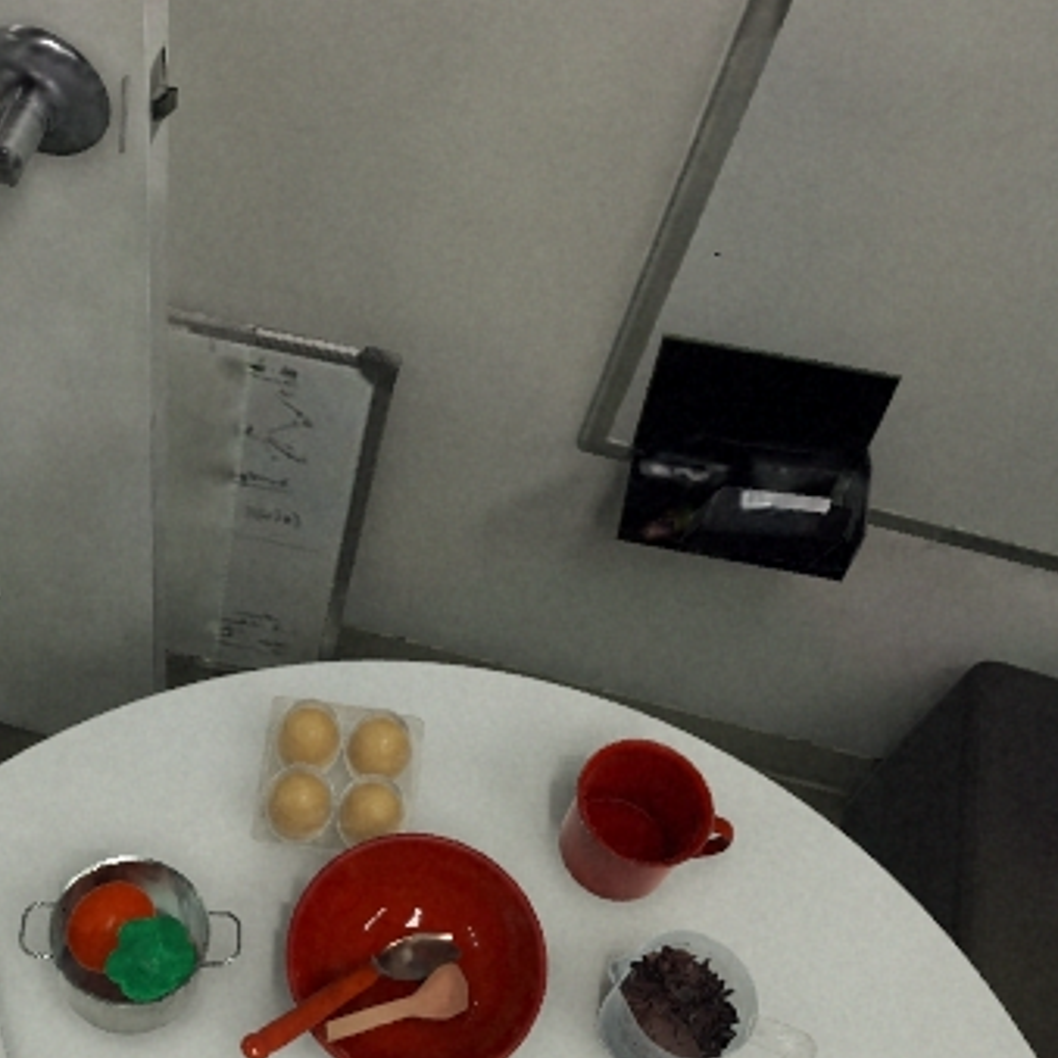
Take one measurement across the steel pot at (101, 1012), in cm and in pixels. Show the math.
True size ≈ 10.2 cm
Edges: (65, 998), (187, 877)
Size in pixels = sqrt((187 - 65)^2 + (998 - 877)^2) = 172 px
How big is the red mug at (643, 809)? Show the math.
True size ≈ 10.8 cm
Edges: (562, 858), (701, 776)
Size in pixels = sqrt((701 - 562)^2 + (858 - 776)^2) = 161 px
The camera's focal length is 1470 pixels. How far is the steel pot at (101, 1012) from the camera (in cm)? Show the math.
Distance = focal length * true size / size in pixels = 1470 * 10.2 / 172 = 87.2 cm
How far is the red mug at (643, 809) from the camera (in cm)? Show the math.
Distance = focal length * true size / size in pixels = 1470 * 10.8 / 161 = 98.6 cm
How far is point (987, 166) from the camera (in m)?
1.05
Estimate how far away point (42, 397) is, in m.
1.20
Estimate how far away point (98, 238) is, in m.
1.03
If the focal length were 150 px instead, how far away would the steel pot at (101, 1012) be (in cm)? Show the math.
Distance = focal length * true size / size in pixels = 150 * 10.2 / 172 = 8.9 cm
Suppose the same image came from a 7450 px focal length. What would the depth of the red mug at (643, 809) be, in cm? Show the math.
Distance = focal length * true size / size in pixels = 7450 * 10.8 / 161 = 499.8 cm
